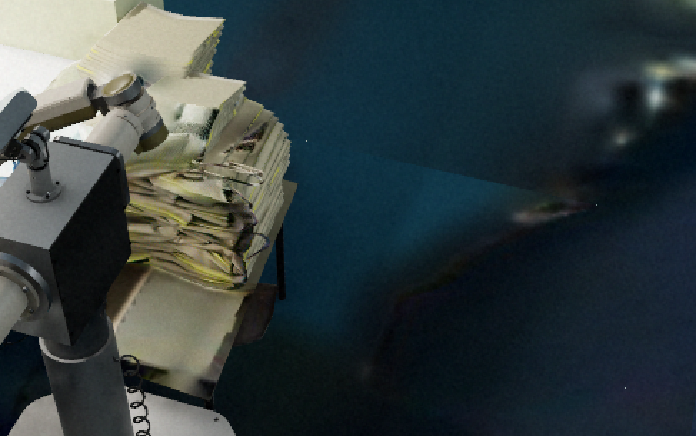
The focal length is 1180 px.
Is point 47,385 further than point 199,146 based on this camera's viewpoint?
Yes

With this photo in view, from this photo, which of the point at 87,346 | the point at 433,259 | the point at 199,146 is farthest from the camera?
the point at 433,259

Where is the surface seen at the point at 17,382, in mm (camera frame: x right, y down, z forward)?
(-1004, 500, 3562)

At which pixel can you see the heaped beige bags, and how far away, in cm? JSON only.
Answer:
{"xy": [249, 210], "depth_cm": 299.4}

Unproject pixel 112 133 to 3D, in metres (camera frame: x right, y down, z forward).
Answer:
(-0.481, -0.172, 2.398)

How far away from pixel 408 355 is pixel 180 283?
80.1cm

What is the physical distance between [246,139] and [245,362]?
0.842 metres

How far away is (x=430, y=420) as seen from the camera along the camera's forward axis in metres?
3.480

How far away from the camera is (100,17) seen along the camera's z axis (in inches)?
130.63

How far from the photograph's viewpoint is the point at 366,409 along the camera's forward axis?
3.506 m

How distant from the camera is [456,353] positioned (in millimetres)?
3665

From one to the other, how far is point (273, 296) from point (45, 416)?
69.3cm

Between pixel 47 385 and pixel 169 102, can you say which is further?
pixel 47 385

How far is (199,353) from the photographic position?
308.5 centimetres

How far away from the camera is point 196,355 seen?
121.32 inches

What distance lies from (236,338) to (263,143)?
52.8 cm

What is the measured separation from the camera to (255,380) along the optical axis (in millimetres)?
3578

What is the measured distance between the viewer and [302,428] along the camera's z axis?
11.334 ft
